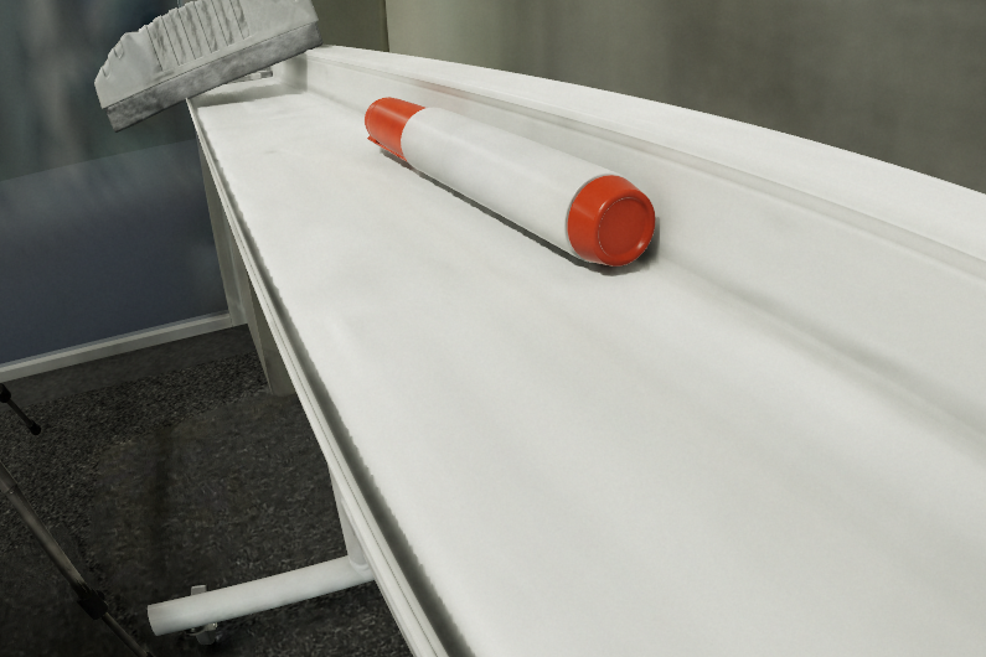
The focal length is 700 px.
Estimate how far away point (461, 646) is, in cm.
5.5
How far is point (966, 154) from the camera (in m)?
0.323
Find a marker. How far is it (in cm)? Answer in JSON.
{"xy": [555, 196], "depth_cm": 13.1}
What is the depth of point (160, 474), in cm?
111.2
